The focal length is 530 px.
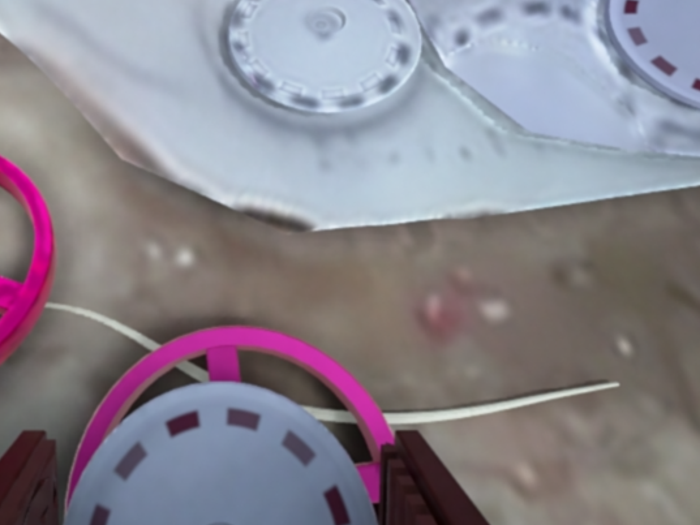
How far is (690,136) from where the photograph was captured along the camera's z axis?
151 mm

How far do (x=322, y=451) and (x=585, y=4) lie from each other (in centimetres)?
14.2

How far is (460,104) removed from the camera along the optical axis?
0.147m

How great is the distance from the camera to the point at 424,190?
13.5cm

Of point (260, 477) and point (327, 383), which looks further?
point (327, 383)

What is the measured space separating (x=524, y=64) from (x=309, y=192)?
0.074m

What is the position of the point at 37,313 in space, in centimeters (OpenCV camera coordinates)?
(-6.7, 1.1, 10.5)

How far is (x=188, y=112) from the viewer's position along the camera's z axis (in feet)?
0.339

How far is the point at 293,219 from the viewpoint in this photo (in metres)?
0.112

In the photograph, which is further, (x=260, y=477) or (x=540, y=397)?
(x=540, y=397)

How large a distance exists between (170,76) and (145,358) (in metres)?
0.059

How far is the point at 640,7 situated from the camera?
16.0 cm

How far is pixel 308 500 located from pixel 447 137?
0.092 meters

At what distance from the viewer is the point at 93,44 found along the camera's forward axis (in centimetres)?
8.7

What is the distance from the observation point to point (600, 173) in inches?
5.81

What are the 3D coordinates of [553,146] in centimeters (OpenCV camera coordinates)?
(4.9, -3.1, 14.9)
